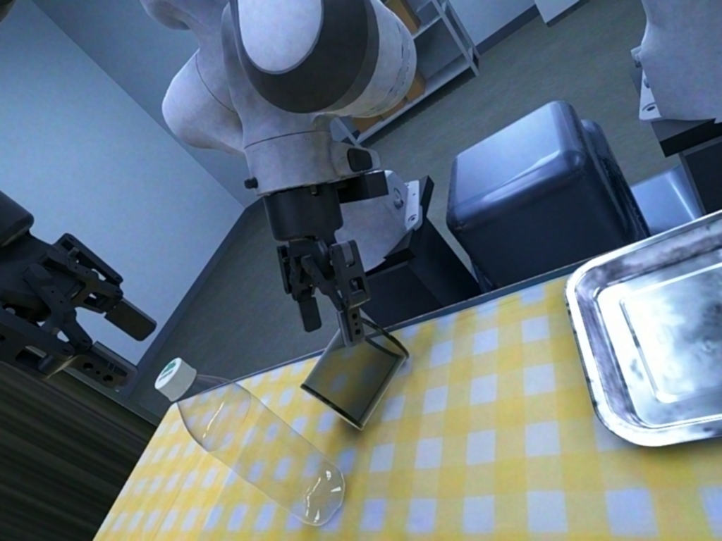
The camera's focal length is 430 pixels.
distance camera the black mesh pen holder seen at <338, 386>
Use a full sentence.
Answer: The range from the camera to the black mesh pen holder seen at <338, 386> is 44.5 centimetres.
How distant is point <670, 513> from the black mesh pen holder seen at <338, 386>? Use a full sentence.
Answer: The distance of the black mesh pen holder seen at <338, 386> from point <670, 513> is about 28.0 centimetres.
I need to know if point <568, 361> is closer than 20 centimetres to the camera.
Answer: No
